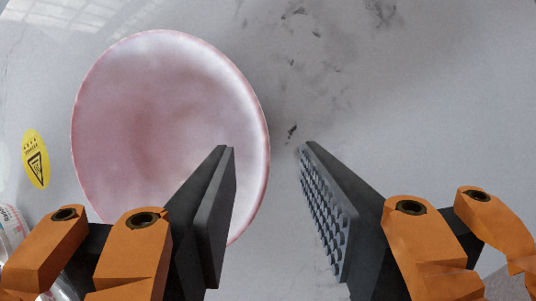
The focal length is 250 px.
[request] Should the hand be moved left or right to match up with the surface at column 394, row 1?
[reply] right
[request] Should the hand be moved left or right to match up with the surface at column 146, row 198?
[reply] left
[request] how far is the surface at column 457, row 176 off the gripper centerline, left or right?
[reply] right: 0.184 metres
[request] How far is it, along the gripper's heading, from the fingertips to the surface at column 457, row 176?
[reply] 0.068 metres
